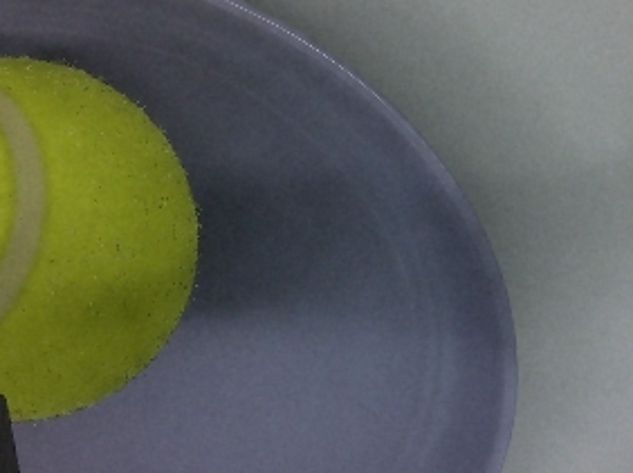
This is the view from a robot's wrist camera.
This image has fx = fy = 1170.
**Question:** What about point (539, 382), within 5 centimetres of the jaw tips? True or false?
**Answer:** False.

**Question:** What about point (115, 104), within 10 centimetres of the jaw tips? True or false?
**Answer:** True.

